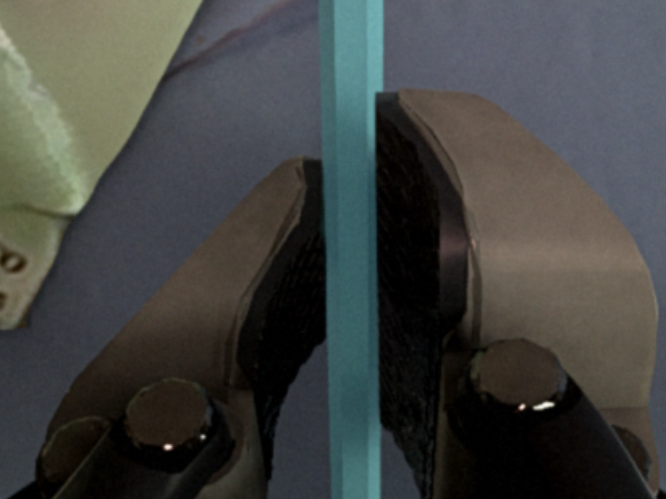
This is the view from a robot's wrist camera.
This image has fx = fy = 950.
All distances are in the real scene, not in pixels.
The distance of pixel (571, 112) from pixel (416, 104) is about 11.4 cm.
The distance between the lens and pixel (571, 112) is 20.0 cm.
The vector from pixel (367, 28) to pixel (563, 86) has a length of 9.5 cm.
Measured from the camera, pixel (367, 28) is 11.4 cm away.
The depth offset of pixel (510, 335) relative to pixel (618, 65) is -11.0 cm.
